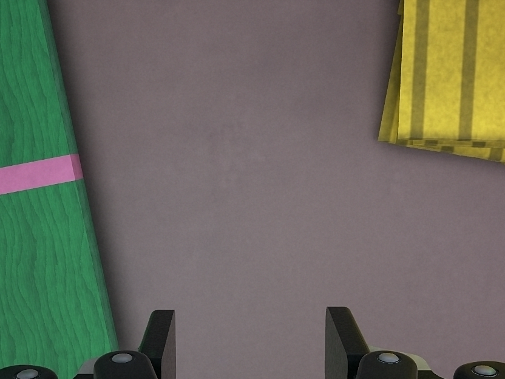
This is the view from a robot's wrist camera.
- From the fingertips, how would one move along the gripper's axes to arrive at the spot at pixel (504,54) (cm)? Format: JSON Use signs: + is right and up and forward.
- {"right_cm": 13.9, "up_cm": 8.2, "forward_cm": 19.8}
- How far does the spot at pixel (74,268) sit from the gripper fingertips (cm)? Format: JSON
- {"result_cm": 21.1}
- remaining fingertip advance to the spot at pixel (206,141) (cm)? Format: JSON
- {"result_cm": 21.3}
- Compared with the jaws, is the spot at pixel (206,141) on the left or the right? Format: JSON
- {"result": "left"}
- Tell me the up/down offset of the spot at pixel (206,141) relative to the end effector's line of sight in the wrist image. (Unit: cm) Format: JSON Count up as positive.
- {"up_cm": 3.4}
